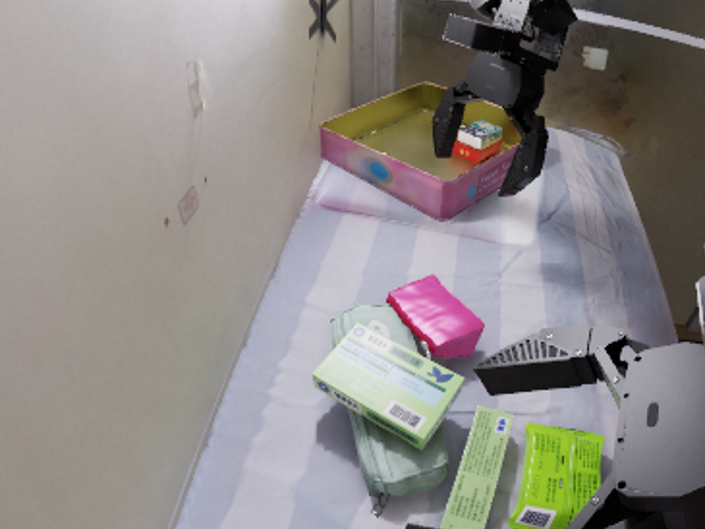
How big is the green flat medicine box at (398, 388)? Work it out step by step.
True span ≈ 12.5 cm
Endpoints: (332, 351), (446, 416)
Span in pixels = √((446 - 332)² + (416 - 351)²) = 131 px
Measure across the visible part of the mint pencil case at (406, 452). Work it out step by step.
True span ≈ 8.0 cm
Endpoints: (359, 463), (445, 444)
Span in pixels = √((445 - 359)² + (463 - 444)²) = 88 px
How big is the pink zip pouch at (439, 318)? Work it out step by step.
True span ≈ 10.4 cm
Endpoints: (413, 282), (467, 356)
Span in pixels = √((467 - 413)² + (356 - 282)²) = 92 px
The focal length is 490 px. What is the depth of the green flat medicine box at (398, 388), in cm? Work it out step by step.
Depth = focal length · true span / span in pixels = 490 · 12.5 / 131 = 46.8 cm
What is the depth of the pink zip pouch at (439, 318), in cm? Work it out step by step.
Depth = focal length · true span / span in pixels = 490 · 10.4 / 92 = 55.4 cm
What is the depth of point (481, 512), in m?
0.373
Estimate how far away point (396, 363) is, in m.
0.454
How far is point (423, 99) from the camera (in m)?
0.974
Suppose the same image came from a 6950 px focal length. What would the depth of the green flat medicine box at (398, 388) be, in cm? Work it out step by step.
Depth = focal length · true span / span in pixels = 6950 · 12.5 / 131 = 663.2 cm
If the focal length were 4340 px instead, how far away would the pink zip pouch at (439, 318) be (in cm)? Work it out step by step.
Depth = focal length · true span / span in pixels = 4340 · 10.4 / 92 = 490.6 cm
